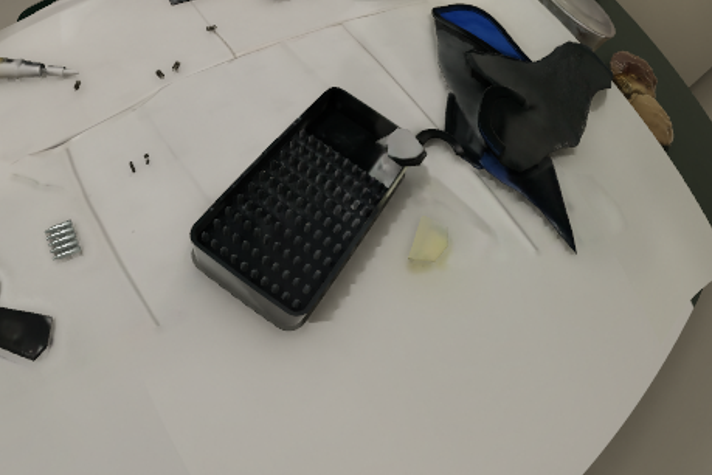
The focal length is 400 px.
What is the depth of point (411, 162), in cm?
29.3
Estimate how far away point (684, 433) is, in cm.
33.6
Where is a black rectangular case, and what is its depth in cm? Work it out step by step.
Position in the image: (252, 227)
Edge pixels: (249, 165), (361, 243)
Size in pixels = √((361 - 249)² + (243 - 165)²) = 136 px
Real size ≈ 9.0 cm
Depth = focal length · real size / size in pixels = 400 · 9.0 / 136 = 26.5 cm
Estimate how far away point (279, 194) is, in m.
0.269
